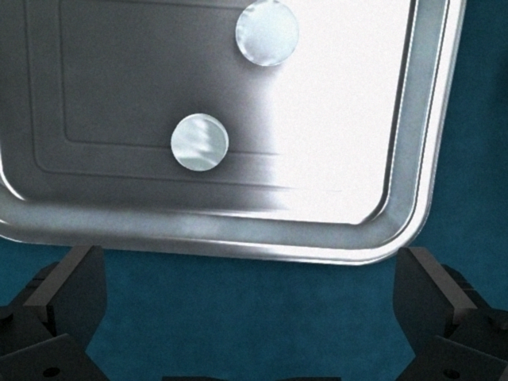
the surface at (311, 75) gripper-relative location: 1.3in right, 1.9in up, 5.2in forward.
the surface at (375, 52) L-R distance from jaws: 2.6in right.
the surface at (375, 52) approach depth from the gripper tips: 5.2in.
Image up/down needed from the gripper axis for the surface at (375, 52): Up.
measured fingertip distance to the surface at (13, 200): 7.5in.
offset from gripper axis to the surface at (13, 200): 5.3in left, 0.8in down.
